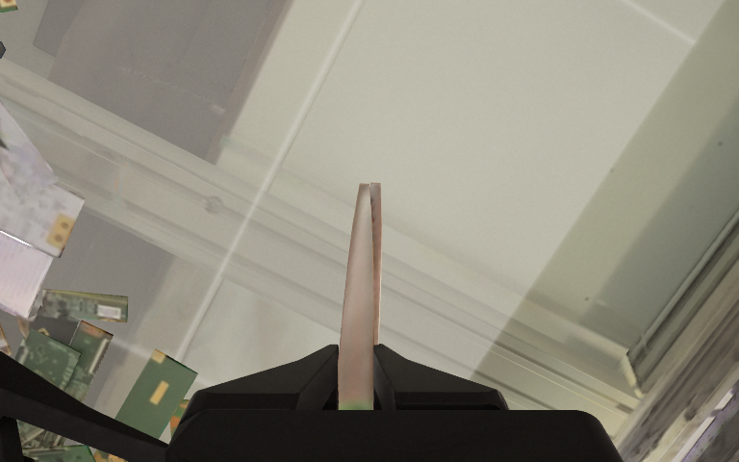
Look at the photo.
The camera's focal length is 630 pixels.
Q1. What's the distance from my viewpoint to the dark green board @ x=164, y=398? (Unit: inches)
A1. ~18.2 in

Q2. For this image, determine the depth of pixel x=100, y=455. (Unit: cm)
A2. ~48.0 cm

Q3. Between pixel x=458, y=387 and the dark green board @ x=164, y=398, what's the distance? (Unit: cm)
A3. ~39.8 cm

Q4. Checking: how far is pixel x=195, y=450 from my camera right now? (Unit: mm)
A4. ~97 mm

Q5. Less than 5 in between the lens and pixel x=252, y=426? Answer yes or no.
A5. Yes

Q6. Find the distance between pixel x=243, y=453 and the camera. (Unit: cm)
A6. ~9.8 cm

